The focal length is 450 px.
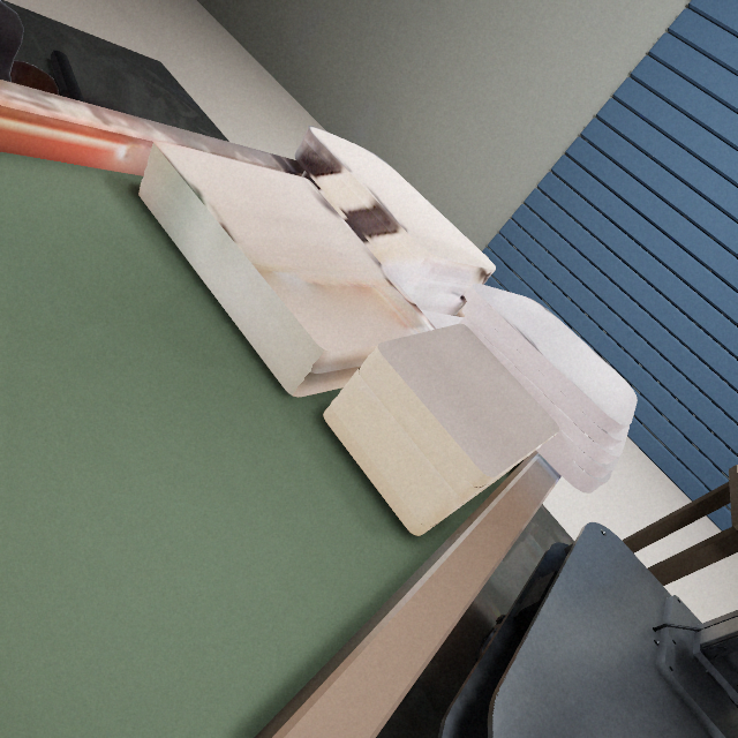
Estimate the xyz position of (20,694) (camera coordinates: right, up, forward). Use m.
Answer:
(-0.096, -0.090, 0.125)

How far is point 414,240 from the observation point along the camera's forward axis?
1.193 feet

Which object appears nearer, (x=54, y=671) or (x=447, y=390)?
(x=54, y=671)

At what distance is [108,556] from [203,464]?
53mm

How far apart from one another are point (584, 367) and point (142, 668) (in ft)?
1.047

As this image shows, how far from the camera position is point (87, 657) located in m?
0.138

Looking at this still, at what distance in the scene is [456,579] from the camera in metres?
0.199

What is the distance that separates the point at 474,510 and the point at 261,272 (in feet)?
0.643

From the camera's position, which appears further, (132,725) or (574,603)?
(574,603)

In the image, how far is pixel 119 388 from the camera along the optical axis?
20.7 centimetres

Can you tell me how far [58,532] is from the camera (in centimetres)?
15.6

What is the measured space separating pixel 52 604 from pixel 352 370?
185 millimetres

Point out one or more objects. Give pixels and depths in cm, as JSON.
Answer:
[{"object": "pale rounded sheets", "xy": [570, 450], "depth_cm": 30.8}]

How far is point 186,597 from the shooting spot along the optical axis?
0.537ft

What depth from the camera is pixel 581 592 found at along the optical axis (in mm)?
673

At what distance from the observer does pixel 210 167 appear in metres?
0.320

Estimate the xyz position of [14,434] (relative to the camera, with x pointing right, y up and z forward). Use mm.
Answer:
(-133, -24, 169)
